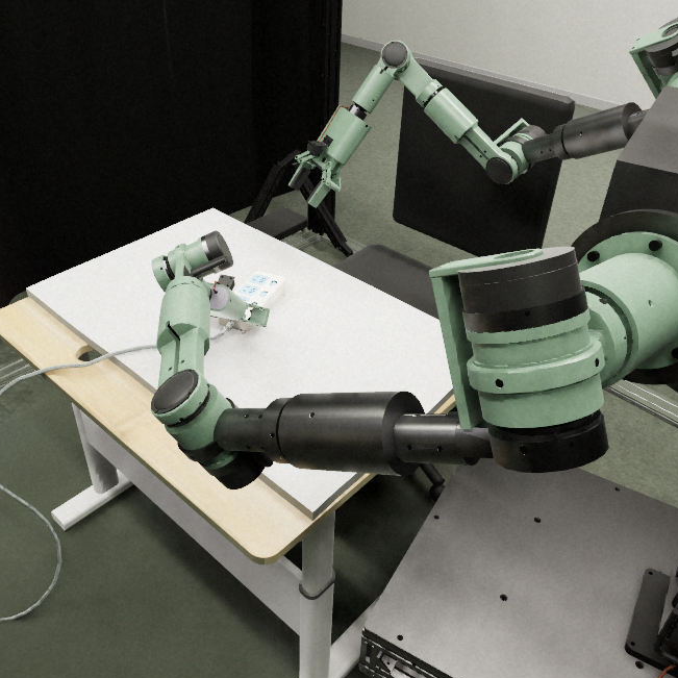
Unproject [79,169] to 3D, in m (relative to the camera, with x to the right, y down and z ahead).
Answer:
(-0.886, -0.580, 2.369)

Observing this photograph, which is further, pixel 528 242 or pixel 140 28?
pixel 140 28

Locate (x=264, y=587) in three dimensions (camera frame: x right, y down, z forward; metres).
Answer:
(-0.138, 0.457, 1.299)

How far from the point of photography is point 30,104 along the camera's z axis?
2.17m

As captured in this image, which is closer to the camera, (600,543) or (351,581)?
(600,543)

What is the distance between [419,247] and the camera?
2.85 m

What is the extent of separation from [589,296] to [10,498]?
166.1 cm

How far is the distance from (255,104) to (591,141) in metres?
1.85

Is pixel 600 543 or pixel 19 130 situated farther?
pixel 19 130

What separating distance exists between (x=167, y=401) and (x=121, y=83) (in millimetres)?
1920

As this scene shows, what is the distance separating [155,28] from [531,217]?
1472 millimetres

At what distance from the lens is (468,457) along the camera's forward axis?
22.60 inches

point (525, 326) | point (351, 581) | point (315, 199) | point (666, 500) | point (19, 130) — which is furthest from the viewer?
point (19, 130)

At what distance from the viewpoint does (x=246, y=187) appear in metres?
3.00

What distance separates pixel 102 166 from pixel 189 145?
39.8cm

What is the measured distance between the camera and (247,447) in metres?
0.72

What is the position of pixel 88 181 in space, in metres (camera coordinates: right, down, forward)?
(-0.872, -0.546, 2.410)

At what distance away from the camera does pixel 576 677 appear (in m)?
1.10

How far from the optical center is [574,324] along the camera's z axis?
48.9cm

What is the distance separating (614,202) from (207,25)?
7.129 feet

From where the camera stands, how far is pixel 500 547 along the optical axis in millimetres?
1281

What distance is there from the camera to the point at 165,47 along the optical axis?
2.40 metres

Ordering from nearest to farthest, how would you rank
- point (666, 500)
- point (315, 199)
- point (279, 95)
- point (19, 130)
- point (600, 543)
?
point (600, 543) → point (315, 199) → point (666, 500) → point (19, 130) → point (279, 95)
